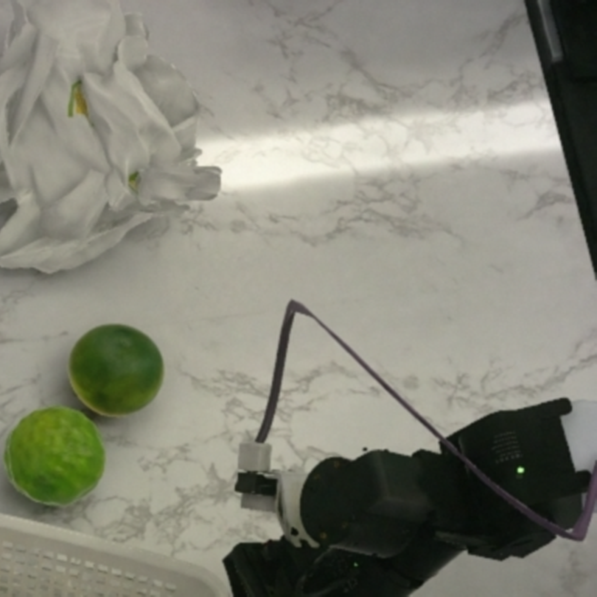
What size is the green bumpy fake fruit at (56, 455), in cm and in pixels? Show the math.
Actual size ≈ 7.8 cm
Edge pixels: (3, 455), (105, 455)
Size in the image = 105 - 3 = 102 px
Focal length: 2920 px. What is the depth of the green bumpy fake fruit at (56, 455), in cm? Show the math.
Depth = focal length × actual size / size in the image = 2920 × 7.8 / 102 = 223.3 cm
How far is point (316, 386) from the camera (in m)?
2.32
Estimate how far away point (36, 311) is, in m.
2.33
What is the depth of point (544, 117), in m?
2.45
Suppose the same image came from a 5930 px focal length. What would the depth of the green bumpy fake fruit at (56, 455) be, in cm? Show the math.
Depth = focal length × actual size / size in the image = 5930 × 7.8 / 102 = 453.5 cm
